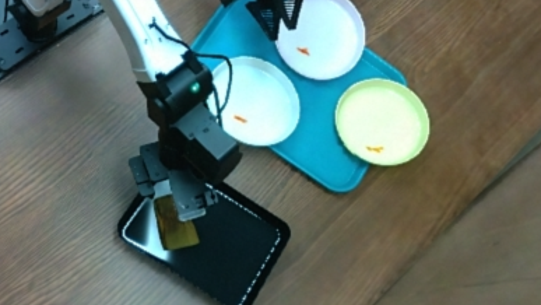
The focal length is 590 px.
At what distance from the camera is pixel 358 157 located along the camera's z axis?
3.785 feet

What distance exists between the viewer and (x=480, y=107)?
1307mm

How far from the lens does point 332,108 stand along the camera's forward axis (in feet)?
3.91

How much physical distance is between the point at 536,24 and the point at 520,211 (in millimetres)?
598

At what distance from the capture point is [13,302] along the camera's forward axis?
2.982 ft

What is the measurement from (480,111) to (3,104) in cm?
95.4

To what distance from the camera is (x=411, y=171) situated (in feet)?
3.97

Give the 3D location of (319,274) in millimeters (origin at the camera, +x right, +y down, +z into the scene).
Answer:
(90, 227, 1086)

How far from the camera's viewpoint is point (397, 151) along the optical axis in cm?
117.8

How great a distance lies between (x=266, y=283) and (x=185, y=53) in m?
0.49

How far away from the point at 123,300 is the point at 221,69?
0.46 meters

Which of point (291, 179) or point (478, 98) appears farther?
point (478, 98)

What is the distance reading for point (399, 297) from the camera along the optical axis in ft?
3.42

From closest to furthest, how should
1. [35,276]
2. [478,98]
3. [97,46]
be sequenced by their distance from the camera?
[35,276]
[97,46]
[478,98]

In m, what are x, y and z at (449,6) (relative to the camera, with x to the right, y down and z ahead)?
(0.384, -0.313, 1.360)

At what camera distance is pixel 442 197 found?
1.21 meters

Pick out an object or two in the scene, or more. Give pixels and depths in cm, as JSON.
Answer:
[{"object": "pale yellow plate", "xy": [376, 109], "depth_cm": 120.8}]

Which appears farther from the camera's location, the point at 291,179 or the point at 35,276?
the point at 291,179
